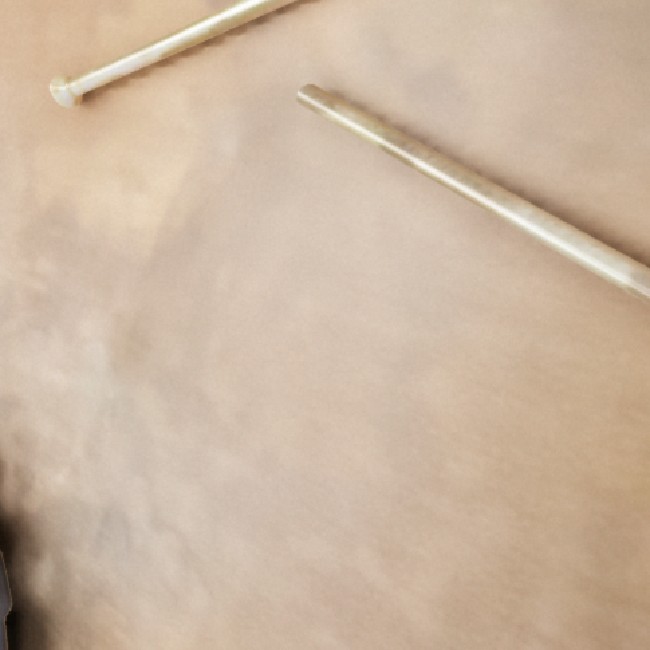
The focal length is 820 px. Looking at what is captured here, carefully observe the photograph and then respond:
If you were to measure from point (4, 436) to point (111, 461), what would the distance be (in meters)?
0.057

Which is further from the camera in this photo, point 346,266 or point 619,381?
point 346,266

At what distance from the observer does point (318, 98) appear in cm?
15.6

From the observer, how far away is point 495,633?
0.140 m

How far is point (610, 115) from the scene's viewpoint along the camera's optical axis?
0.126 meters

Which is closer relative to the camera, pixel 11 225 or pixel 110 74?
pixel 110 74

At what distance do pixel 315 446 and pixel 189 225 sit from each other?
0.199 feet

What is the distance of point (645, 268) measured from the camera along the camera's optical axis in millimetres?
118

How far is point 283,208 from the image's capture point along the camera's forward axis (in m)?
0.170

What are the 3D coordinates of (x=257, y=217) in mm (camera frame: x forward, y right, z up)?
(175, -14, 23)

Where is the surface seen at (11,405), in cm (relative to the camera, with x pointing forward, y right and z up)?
(24.5, -9.6, -2.5)

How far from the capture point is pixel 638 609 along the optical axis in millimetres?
124

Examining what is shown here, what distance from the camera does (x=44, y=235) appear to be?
0.229m

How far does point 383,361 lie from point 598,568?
52 mm

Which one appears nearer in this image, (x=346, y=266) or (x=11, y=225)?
(x=346, y=266)

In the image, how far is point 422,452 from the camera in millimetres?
149

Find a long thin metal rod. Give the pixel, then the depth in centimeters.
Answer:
(611, 268), 12.0 centimeters

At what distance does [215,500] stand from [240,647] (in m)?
0.034
